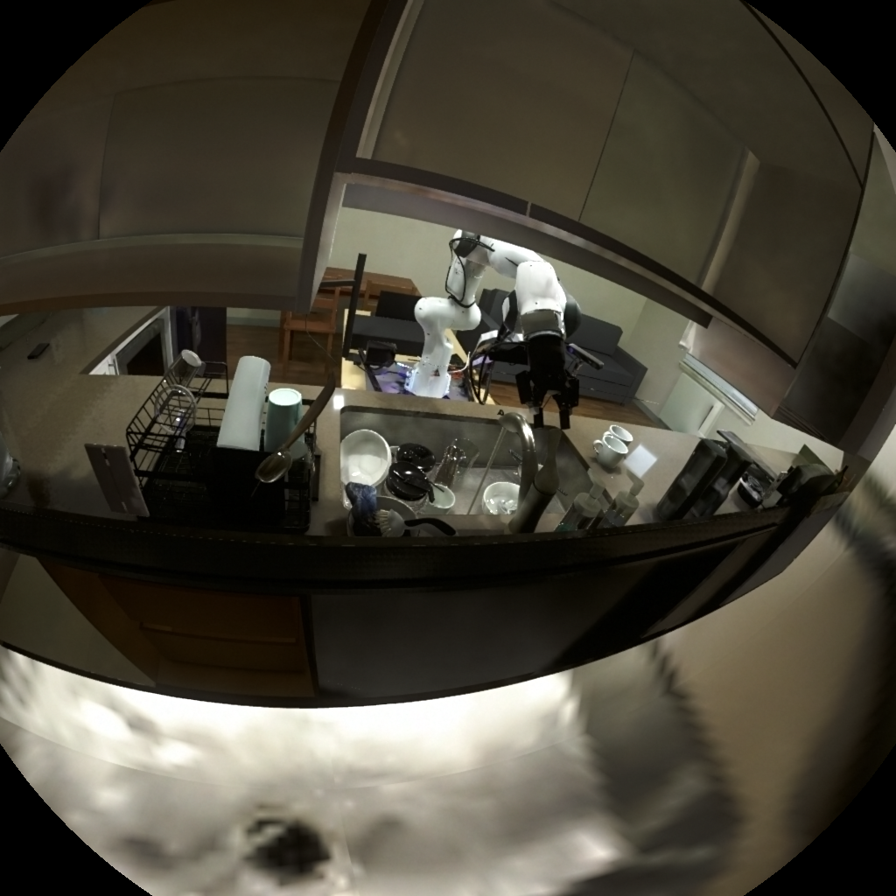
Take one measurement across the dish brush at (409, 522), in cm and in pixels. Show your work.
Actual size ≈ 12.4 cm
Endpoints: (375, 522), (446, 522)
Apparent size = 446 - 375 = 71 px
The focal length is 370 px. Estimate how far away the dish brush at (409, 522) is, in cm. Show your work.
Depth = focal length · actual size / apparent size = 370 · 12.4 / 71 = 64.6 cm
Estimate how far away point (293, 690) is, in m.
0.989
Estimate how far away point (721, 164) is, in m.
0.503
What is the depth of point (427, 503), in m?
0.953
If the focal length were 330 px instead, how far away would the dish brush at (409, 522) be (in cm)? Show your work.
Depth = focal length · actual size / apparent size = 330 · 12.4 / 71 = 57.6 cm
